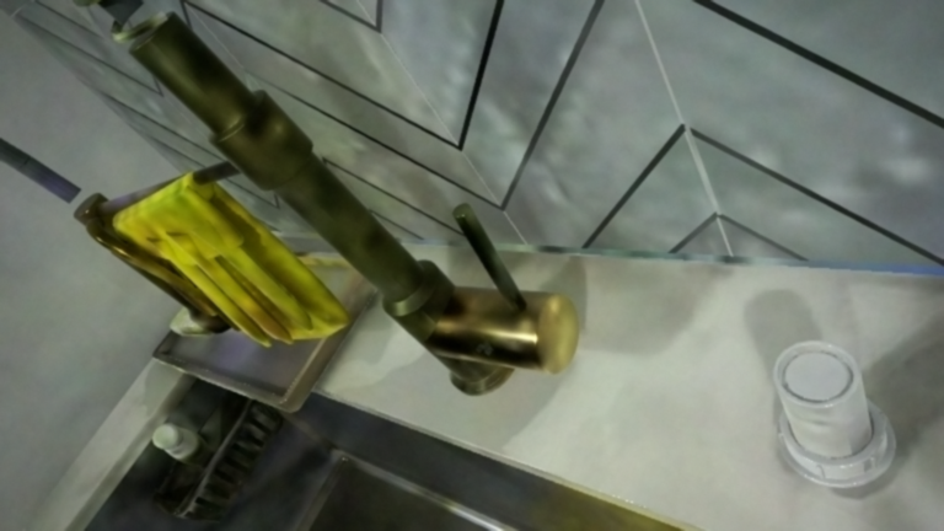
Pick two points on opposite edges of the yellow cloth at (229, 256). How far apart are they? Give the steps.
Actual size ≈ 15.4 cm
Opposite edges: (148, 196), (332, 334)
Size in the image = √((332 − 148)² + (334 − 196)²) = 230 px
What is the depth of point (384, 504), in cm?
67.5
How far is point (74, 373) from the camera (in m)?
0.60
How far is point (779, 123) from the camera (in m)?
0.26
